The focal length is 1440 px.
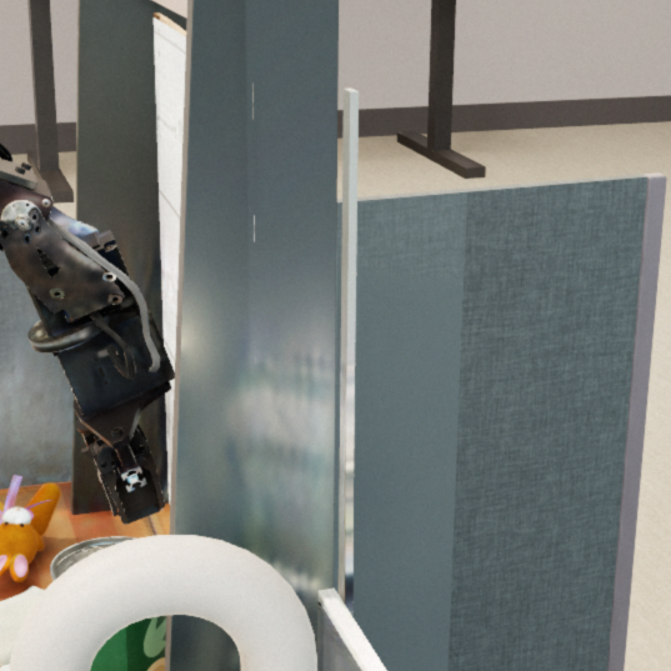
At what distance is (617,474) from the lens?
1279 mm

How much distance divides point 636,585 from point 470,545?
0.850 metres

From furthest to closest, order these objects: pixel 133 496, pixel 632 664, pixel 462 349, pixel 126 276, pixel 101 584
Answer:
pixel 632 664 > pixel 462 349 > pixel 133 496 > pixel 126 276 > pixel 101 584

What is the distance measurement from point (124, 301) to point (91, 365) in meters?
0.036

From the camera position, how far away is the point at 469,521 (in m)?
1.234

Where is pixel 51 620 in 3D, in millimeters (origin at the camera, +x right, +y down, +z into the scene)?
(-92, 92, 462)

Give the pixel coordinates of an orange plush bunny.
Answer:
(20, 536)

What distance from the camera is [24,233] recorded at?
659mm

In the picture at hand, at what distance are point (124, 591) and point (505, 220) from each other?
2.452 feet

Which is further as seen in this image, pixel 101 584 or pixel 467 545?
pixel 467 545

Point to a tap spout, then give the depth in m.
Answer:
[73, 597], 0.462 m

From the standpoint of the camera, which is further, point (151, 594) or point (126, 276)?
point (126, 276)

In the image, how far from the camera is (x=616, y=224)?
47.22 inches

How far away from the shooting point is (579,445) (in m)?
1.254

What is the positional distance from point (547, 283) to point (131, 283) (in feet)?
1.911

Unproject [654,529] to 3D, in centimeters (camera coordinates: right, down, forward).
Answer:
(48.5, 29.5, 218.8)

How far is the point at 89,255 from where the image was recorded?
671mm

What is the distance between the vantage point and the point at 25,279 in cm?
66.7

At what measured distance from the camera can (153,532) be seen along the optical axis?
976 mm
